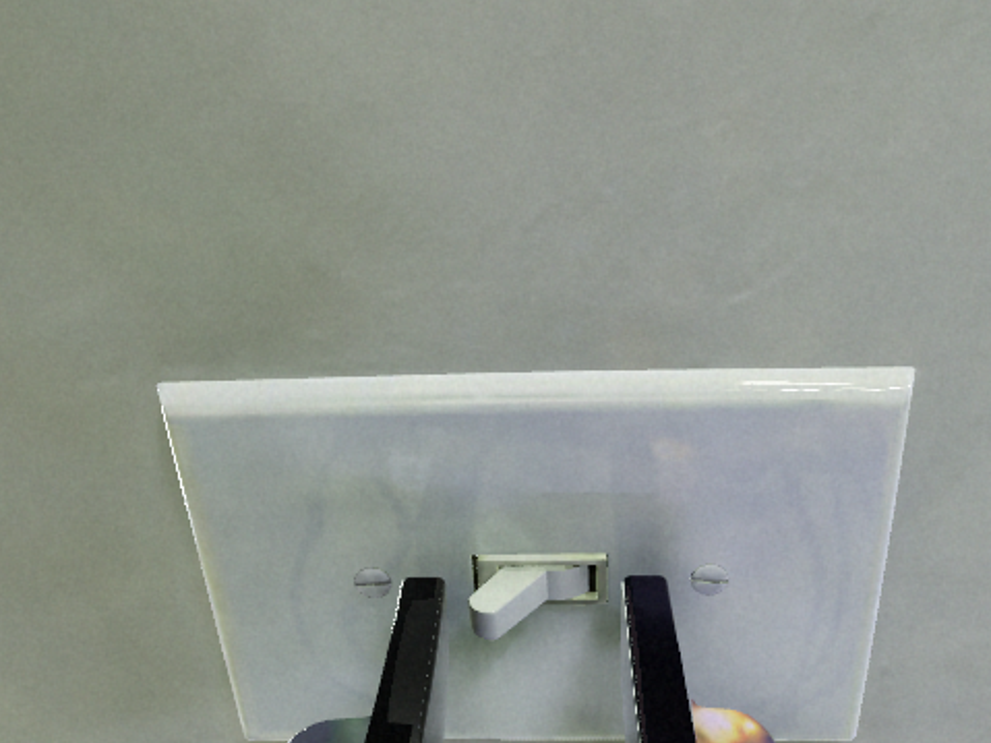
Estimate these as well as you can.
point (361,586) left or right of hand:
left
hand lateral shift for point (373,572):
left by 3 centimeters
